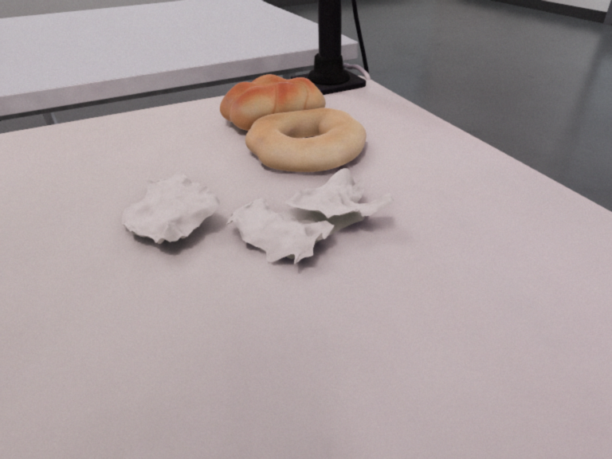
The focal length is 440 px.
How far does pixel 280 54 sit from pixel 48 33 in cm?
51.0

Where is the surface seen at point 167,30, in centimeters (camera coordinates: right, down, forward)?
(-26.4, -38.0, 84.1)

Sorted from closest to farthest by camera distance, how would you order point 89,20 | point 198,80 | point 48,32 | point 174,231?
point 174,231 → point 198,80 → point 48,32 → point 89,20

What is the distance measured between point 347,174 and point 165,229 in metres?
0.134

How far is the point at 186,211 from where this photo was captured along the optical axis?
0.970ft

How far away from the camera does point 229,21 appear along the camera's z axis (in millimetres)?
892

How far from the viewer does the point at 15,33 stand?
2.855ft

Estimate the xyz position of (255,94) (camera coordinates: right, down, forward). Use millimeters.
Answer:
(-48, -129, 420)

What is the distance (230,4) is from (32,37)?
0.437 m

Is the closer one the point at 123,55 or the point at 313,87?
the point at 313,87

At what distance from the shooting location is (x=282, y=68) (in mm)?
692

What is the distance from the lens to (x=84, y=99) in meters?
0.604

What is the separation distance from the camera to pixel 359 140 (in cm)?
37.9

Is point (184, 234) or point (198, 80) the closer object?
point (184, 234)

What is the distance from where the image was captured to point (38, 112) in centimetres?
64.4

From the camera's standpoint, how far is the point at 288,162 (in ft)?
1.188

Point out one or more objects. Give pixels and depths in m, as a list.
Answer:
- ring bread (280, 151): 0.362 m
- white crumpled tissue (272, 237): 0.287 m

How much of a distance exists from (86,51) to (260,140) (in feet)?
1.752
